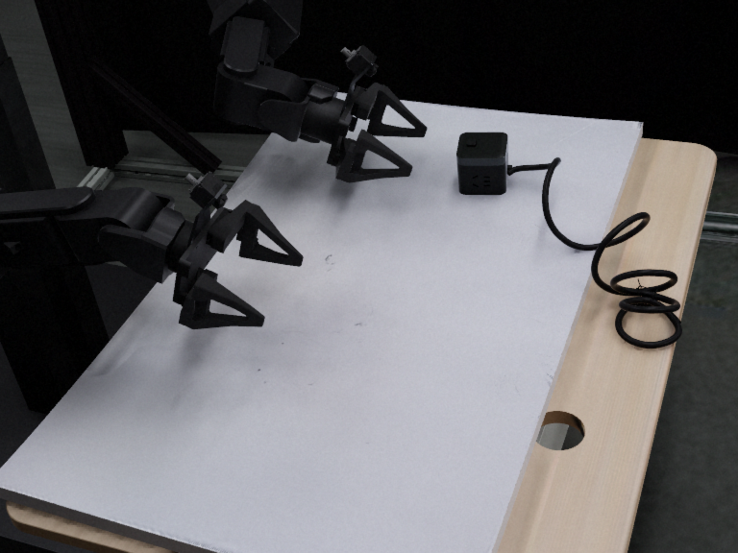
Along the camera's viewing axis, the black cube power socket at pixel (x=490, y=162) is 1.36 m out.
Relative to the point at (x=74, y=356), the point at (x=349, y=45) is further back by 0.75 m.
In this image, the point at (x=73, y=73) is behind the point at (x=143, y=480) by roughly 1.48 m.
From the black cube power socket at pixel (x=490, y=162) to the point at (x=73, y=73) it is 1.50 m.
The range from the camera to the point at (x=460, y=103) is 2.61 m.
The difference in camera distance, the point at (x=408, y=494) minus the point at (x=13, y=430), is -0.72 m.
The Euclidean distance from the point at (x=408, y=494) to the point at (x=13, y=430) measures 0.95 m.
